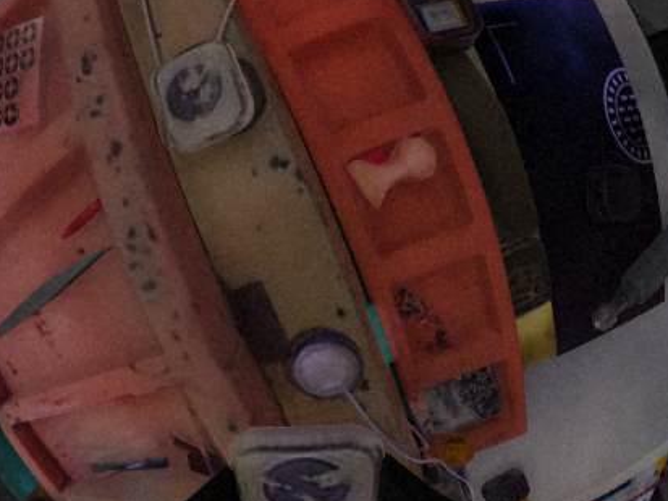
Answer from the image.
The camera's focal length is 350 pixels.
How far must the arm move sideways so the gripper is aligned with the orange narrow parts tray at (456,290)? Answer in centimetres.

About 9.5 cm right, I think.

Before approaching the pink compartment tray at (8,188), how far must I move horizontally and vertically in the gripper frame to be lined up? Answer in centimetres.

It's 14.9 cm left and 10.2 cm up in the gripper's frame.

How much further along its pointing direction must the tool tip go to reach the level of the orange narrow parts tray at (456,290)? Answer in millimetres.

Around 116 mm forward.

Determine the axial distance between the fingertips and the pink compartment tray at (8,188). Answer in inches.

2.0 in ahead.

